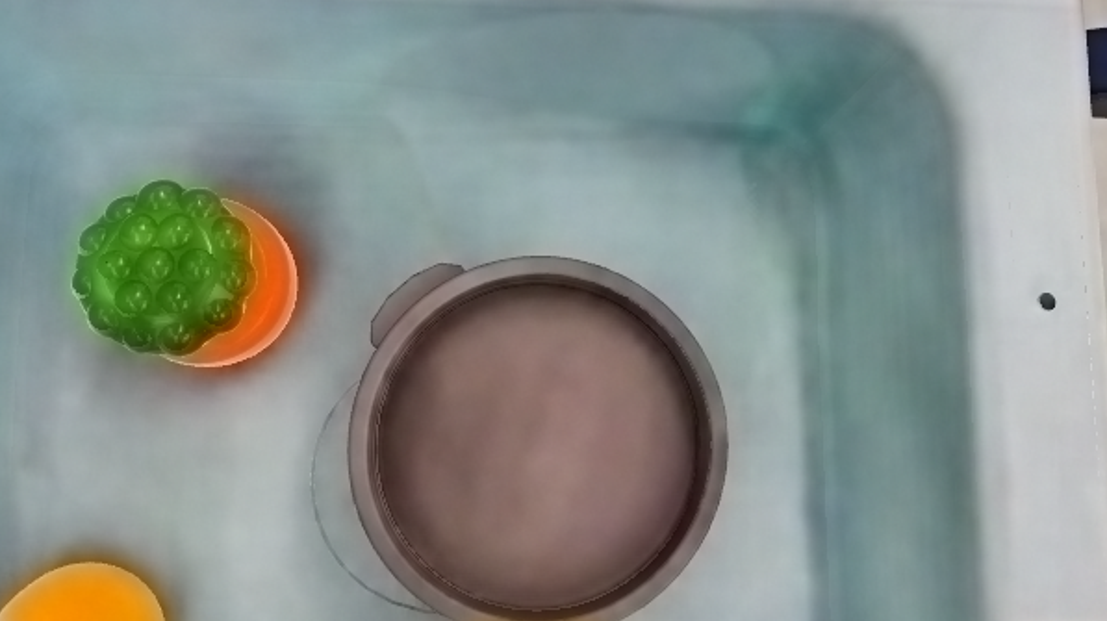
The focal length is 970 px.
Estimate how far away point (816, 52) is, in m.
0.20
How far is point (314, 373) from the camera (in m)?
0.22
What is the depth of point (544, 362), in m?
0.17
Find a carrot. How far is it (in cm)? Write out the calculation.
Position in the image: (162, 256)
Opposite edges: (77, 247), (295, 300)
Span in the image = sqrt((295 - 77)^2 + (300 - 247)^2) = 224 px
True span ≈ 4.3 cm
Distance = focal length * true span / span in the image = 970 * 4.3 / 224 = 18.6 cm
